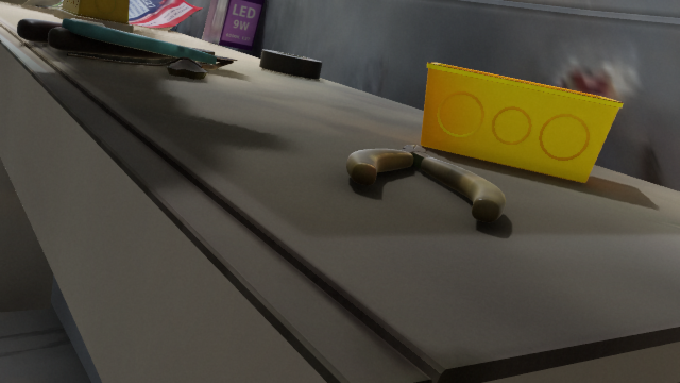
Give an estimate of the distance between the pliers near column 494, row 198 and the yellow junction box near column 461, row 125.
15.0 centimeters
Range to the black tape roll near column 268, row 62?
69.3 centimeters
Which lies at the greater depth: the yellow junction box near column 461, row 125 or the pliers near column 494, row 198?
The yellow junction box
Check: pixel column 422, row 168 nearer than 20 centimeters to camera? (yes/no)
No
